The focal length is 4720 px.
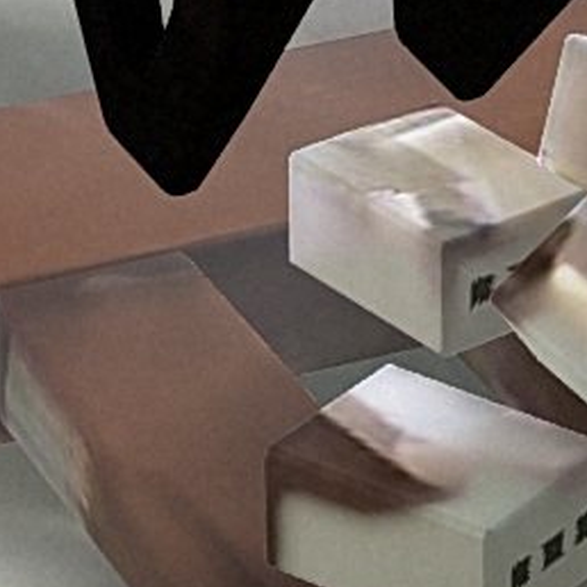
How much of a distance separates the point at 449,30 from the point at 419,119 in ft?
0.241

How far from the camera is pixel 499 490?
1.738ft

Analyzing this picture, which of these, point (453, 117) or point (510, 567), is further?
point (453, 117)

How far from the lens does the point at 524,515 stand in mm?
526

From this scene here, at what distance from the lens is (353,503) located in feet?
1.748

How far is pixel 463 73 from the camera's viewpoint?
537 millimetres

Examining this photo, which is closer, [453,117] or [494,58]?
[494,58]

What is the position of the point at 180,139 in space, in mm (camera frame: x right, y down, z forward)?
(-12, -17, 508)

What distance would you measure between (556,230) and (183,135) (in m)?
0.075

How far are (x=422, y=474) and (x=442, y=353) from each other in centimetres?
5.6

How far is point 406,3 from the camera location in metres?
0.543

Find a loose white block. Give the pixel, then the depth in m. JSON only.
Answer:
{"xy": [428, 513], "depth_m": 0.526}

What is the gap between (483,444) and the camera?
53.8cm

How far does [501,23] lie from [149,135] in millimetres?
43

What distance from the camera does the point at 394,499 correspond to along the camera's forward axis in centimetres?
52.9

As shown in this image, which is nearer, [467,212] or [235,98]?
[235,98]

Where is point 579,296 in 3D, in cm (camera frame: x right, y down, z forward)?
(3.4, 0.0, 56.0)

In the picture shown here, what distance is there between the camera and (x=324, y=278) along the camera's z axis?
1.982 feet
